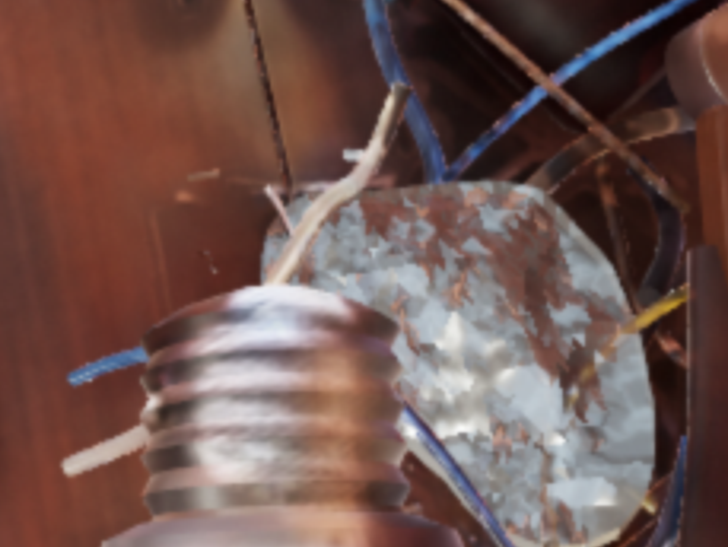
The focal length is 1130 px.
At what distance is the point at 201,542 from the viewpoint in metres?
0.090

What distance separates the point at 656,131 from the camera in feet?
0.768

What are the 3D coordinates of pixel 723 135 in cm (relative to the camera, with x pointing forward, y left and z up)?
(20.2, -6.0, 2.3)

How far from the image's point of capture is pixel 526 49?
0.749 ft

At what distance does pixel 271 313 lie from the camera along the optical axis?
99mm

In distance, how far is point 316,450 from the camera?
0.096 m

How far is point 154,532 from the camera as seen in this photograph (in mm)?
94

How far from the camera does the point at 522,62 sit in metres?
0.211

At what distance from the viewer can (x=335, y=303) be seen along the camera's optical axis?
102 mm

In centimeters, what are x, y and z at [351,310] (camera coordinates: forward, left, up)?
(10.1, 0.1, -0.3)

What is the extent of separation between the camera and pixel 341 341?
100mm

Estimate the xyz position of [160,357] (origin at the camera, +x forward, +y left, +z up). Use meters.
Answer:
(0.103, 0.019, -0.008)
